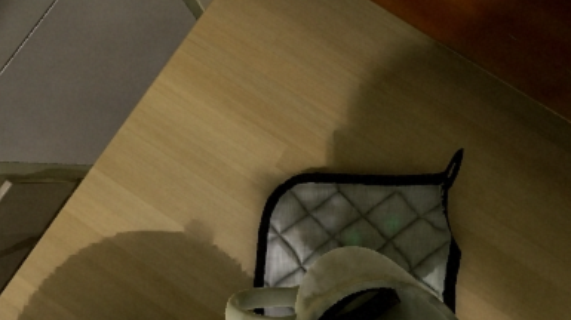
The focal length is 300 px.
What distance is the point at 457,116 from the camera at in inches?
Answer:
10.0 inches
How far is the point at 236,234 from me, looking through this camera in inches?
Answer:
10.4 inches
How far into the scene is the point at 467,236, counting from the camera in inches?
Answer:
9.8 inches
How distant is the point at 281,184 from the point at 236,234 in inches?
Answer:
2.3 inches
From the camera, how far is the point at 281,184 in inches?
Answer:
10.1 inches
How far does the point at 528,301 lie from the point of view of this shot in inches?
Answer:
9.6 inches
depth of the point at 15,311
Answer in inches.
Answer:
10.8 inches
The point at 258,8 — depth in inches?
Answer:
10.7 inches
